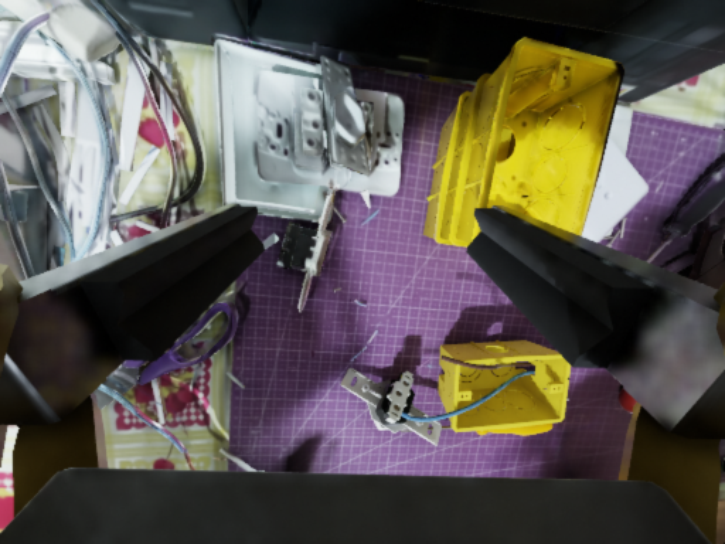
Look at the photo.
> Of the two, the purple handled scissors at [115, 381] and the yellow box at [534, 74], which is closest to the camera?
The closer one is the yellow box.
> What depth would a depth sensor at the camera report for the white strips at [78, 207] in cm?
About 19.3 centimetres from the camera.
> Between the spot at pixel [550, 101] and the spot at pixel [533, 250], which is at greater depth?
the spot at pixel [550, 101]
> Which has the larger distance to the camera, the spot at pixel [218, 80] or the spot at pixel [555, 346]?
The spot at pixel [218, 80] is deeper.
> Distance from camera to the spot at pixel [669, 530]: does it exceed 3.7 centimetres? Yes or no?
no
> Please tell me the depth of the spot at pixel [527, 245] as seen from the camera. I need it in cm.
About 7.1 centimetres.
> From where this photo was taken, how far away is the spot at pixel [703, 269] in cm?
Roughly 24.8 centimetres from the viewpoint.
